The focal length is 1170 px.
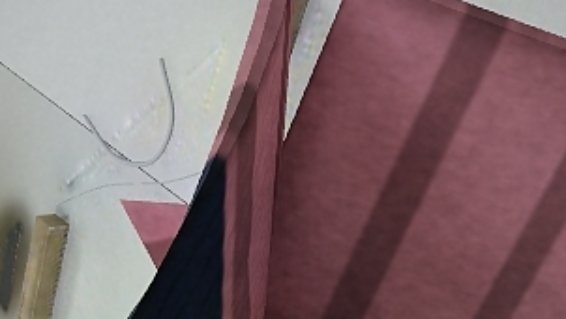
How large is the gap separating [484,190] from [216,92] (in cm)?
88.1

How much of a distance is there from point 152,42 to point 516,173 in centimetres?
96.3

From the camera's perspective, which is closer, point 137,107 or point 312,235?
point 312,235

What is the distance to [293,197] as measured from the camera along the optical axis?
8.24 inches

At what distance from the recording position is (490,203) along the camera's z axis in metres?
0.208

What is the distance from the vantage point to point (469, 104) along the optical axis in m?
0.200

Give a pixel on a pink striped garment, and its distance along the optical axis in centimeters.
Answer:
(398, 269), 21.5 centimeters

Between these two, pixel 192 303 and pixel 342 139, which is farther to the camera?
pixel 342 139

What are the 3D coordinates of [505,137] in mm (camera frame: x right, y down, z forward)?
(38, -4, 202)

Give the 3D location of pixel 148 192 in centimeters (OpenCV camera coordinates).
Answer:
(-13.4, 3.3, 115.9)

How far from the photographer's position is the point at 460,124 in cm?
20.2

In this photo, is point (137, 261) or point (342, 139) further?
point (137, 261)

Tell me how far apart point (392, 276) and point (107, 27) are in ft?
3.334

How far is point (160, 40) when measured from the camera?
1138 millimetres

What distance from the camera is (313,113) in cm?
20.3

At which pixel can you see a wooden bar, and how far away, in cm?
(36,278), 126.5 cm

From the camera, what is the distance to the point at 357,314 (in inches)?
8.63

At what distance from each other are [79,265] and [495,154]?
1085 mm

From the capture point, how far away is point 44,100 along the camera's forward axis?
1.291 m
